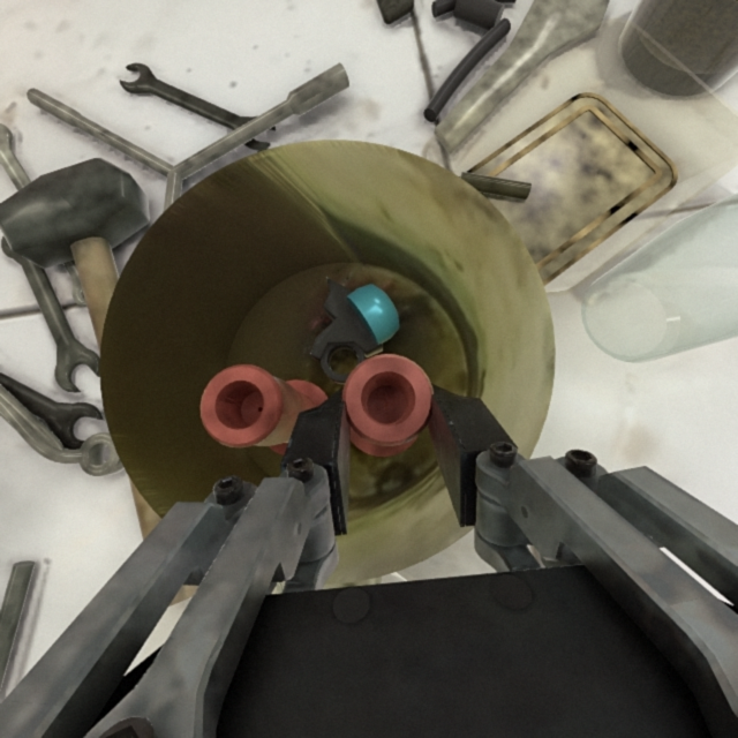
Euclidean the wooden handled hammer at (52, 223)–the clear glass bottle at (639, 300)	31cm.
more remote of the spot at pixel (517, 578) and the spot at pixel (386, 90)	The spot at pixel (386, 90).
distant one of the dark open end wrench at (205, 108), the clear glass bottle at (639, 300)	The dark open end wrench.
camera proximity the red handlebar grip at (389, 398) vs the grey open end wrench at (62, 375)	The red handlebar grip.
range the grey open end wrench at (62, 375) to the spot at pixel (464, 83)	33cm.
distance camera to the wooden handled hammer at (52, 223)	21cm.
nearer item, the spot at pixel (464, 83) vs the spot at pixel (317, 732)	The spot at pixel (317, 732).
